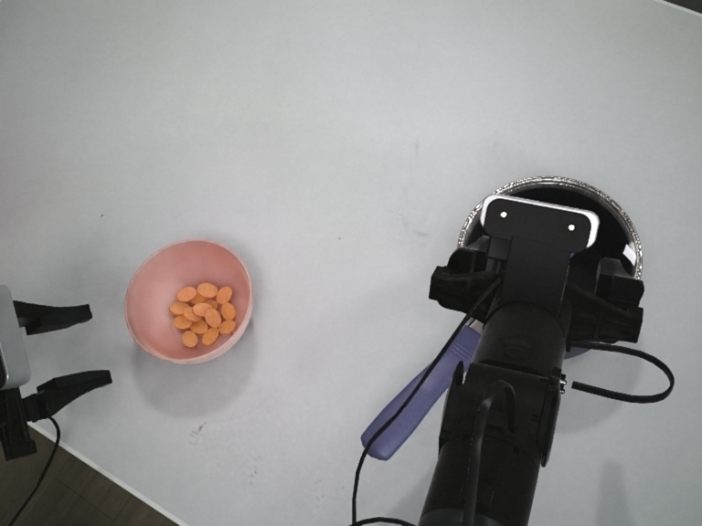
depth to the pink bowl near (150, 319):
94.6 cm
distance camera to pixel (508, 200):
61.1 cm
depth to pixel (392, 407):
78.6 cm
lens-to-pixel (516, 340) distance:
57.5 cm
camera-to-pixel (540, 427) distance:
52.0 cm
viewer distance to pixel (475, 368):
54.2 cm
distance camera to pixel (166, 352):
92.5 cm
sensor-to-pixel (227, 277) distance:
95.8 cm
